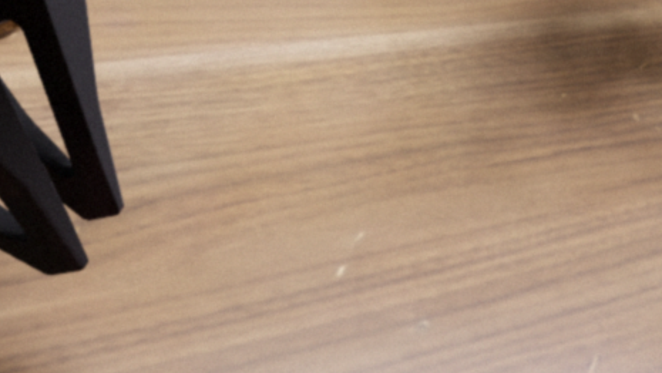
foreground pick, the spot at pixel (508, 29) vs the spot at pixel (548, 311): The spot at pixel (548, 311).
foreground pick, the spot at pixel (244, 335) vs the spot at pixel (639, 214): The spot at pixel (244, 335).
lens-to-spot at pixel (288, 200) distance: 40.0 centimetres.
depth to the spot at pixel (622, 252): 41.4 centimetres.
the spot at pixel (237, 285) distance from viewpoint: 37.1 centimetres.
